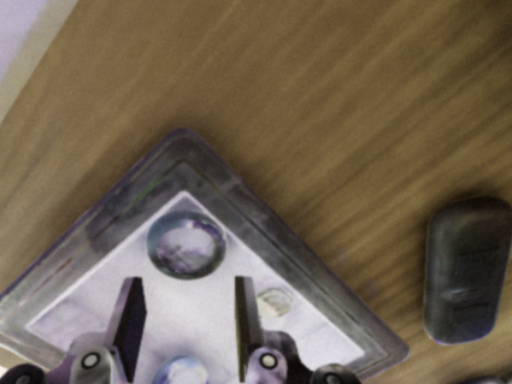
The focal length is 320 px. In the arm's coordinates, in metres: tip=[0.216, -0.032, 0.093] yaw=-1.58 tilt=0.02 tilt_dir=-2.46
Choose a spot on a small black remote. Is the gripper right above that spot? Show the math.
Small black remote: at (480, 232)
Spot straight below the gripper: (190, 279)
Error right in the picture ≈ 0.129 m
Error up in the picture ≈ 0.026 m
Picture right, in the arm's axes = (cos(yaw), sin(yaw)) = (cos(-1.58), sin(-1.58)) = (-0.009, -1.000)
Picture up, in the arm's axes = (-sin(yaw), cos(yaw)) = (1.000, -0.009)
Move = error right × picture right + error up × picture up = 0.129 × (-0.009, -1.000) + 0.026 × (1.000, -0.009) = (0.025, -0.129) m
Goal = tip + move = (0.216, -0.032) + (0.025, -0.129) = (0.241, -0.161) m
Distance to move = √(0.025² + (-0.129)²) = 0.131 m
Lined up (within 0.02 m)? 0.131 ≥ 0.02, so no
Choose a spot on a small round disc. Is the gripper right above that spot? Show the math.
Small round disc: at (272, 303)
Spot straight below the gripper: (190, 279)
Error right in the picture ≈ 0.042 m
Error up in the picture ≈ -0.024 m
Picture right, in the arm's axes = (cos(yaw), sin(yaw)) = (cos(-1.58), sin(-1.58)) = (-0.009, -1.000)
Picture up, in the arm's axes = (-sin(yaw), cos(yaw)) = (1.000, -0.009)
Move = error right × picture right + error up × picture up = 0.042 × (-0.009, -1.000) + (-0.024) × (1.000, -0.009) = (-0.024, -0.042) m
Goal = tip + move = (0.216, -0.032) + (-0.024, -0.042) = (0.192, -0.074) m
Distance to move = √((-0.024)² + (-0.042)²) = 0.048 m
Lined up (within 0.02 m)? 0.048 ≥ 0.02, so no
